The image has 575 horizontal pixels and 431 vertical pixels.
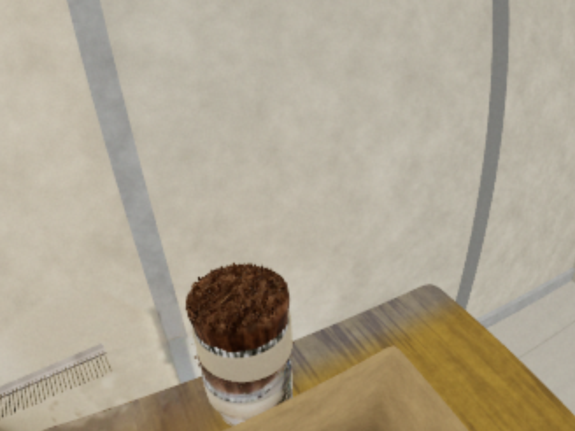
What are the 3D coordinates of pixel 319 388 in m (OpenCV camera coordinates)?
(0.025, 0.116, 0.268)

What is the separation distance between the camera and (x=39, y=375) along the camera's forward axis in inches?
8.57

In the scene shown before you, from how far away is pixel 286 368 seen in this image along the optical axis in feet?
1.205

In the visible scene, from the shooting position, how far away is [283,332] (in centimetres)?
33.3

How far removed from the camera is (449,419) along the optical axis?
0.237 metres

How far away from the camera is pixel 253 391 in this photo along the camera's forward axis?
0.340 meters

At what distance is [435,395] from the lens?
0.255 meters

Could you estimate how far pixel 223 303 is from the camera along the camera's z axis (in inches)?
12.80

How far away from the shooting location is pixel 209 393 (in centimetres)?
35.9

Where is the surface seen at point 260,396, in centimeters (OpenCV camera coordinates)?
(-2.1, 16.0, 34.5)
